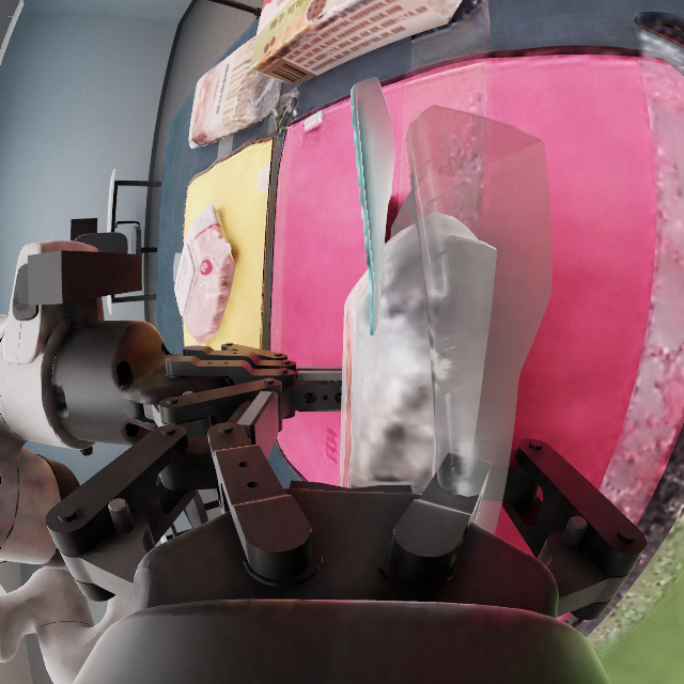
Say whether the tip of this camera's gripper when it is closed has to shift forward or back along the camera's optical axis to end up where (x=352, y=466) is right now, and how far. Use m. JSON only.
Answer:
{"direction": "back", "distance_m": 0.047}

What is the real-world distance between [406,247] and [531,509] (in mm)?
92

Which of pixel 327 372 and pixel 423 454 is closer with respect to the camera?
pixel 423 454

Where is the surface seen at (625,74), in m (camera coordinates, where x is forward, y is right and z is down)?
(0.073, 0.110, -0.104)

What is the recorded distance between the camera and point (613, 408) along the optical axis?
0.103 metres

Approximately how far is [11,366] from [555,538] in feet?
0.818

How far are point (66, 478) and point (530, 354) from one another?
33.4 centimetres

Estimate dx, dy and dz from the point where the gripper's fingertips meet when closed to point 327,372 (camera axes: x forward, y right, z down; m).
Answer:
(0.035, -0.011, -0.017)

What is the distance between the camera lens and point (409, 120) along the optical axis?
158 mm

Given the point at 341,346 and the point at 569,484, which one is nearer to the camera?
the point at 569,484

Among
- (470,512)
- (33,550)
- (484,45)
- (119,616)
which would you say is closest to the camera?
(470,512)

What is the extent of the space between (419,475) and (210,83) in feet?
1.540

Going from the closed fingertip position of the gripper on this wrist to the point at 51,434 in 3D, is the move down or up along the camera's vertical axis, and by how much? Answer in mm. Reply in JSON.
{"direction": "down", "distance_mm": 19}

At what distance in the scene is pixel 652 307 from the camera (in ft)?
0.288

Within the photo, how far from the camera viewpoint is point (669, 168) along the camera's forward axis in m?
0.072

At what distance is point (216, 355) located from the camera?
18.9 cm

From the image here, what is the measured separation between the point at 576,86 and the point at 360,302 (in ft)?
0.425

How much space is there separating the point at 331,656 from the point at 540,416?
0.139m

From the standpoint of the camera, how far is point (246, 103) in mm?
269

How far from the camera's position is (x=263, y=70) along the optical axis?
8.08 inches

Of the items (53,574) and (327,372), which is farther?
(53,574)

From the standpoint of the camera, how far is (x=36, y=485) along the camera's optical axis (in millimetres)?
164

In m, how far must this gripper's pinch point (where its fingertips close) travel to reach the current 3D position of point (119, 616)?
0.544

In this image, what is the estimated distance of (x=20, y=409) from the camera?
134 millimetres

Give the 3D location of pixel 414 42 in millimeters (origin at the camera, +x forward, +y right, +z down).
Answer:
(147, 42, -174)

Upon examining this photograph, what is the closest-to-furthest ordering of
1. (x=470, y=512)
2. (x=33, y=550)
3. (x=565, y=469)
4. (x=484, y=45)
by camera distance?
(x=470, y=512) → (x=565, y=469) → (x=484, y=45) → (x=33, y=550)

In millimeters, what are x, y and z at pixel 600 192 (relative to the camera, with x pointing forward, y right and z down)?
(97, 97, -56)
